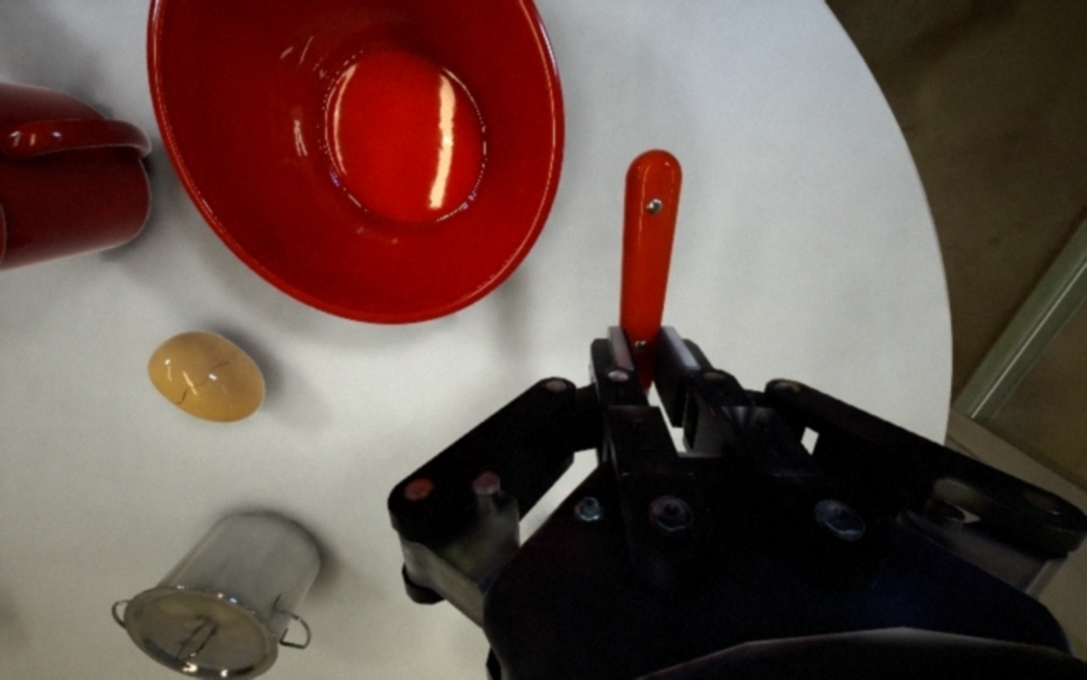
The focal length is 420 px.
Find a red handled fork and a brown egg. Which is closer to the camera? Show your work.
Red handled fork: pixel (657, 177), depth ≈ 13.2 cm
Brown egg: pixel (177, 367), depth ≈ 23.3 cm
Depths: 13.2 < 23.3
Closer: red handled fork
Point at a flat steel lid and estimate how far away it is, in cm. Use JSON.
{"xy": [229, 629], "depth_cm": 28.0}
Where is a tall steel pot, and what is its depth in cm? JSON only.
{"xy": [273, 550], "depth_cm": 30.8}
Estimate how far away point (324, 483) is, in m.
0.32
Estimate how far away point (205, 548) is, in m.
0.29
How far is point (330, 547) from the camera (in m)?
0.34
